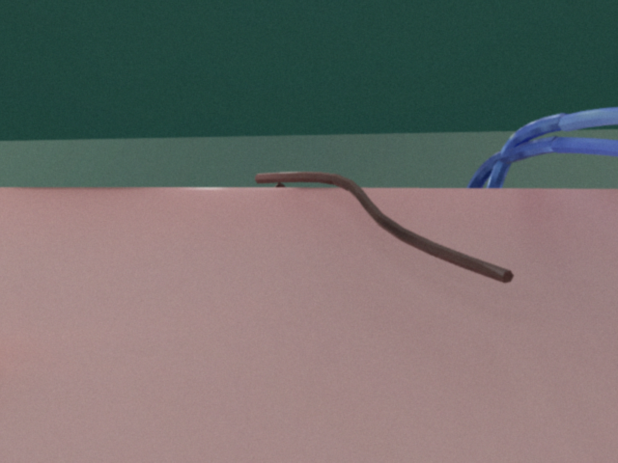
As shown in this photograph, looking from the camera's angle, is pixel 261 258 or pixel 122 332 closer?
pixel 122 332

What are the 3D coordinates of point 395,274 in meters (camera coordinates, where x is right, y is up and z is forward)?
(0.030, -0.015, 0.458)

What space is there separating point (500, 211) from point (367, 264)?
6.8cm

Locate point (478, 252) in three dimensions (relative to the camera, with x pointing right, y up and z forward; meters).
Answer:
(0.060, -0.007, 0.472)

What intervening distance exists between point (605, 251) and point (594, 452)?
0.13m

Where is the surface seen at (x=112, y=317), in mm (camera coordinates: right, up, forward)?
(-65, -29, 437)

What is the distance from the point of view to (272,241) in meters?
0.49

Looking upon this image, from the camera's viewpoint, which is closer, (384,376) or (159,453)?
(159,453)

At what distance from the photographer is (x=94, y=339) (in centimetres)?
42.4

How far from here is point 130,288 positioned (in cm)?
45.7

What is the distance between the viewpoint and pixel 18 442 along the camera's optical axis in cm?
36.8

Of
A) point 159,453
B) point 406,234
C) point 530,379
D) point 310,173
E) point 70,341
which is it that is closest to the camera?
point 159,453

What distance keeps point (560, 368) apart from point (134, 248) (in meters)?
0.17

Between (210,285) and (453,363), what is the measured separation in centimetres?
9.9

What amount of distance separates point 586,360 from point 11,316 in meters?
0.19

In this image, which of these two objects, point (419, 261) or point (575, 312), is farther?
point (419, 261)

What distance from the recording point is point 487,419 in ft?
1.21

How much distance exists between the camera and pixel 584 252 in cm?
46.8

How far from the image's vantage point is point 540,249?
0.47m

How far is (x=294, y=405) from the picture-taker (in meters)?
0.38

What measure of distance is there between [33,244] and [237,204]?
0.08 m

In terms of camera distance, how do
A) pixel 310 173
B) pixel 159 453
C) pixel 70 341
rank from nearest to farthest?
pixel 159 453 < pixel 70 341 < pixel 310 173

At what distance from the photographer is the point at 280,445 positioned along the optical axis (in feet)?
1.18
